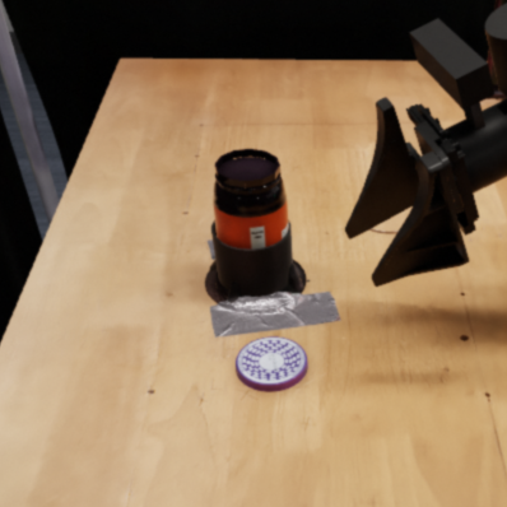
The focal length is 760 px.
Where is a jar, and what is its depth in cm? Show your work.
Location: (259, 194)
Edge pixels: (244, 149), (254, 248)
Size in pixels = sqrt((254 - 244)^2 + (248 - 149)^2) = 100 px
True size ≈ 9.6 cm
Depth = focal length * true size / size in pixels = 760 * 9.6 / 100 = 73.0 cm
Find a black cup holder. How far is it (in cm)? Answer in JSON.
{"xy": [263, 301], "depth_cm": 76.4}
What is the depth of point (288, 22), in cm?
126.9
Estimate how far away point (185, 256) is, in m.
0.828
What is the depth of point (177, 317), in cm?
75.3
